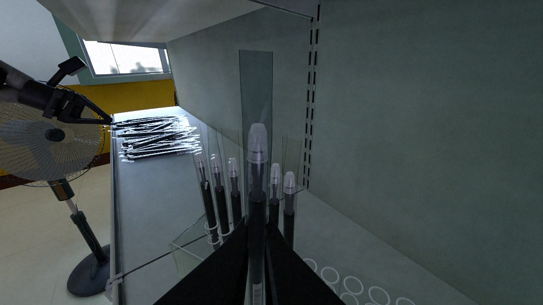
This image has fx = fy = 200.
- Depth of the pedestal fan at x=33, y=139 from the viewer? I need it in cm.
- 82.6 cm
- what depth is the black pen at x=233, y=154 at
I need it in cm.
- 15.7 cm
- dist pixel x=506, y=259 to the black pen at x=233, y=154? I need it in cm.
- 23.8 cm
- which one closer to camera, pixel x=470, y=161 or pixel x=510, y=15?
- pixel x=510, y=15
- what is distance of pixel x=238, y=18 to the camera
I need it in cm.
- 38.4 cm
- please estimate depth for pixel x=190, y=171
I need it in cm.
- 41.7 cm
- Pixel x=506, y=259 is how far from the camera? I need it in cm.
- 16.5 cm
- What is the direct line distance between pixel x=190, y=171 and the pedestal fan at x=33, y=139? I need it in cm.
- 91.1 cm
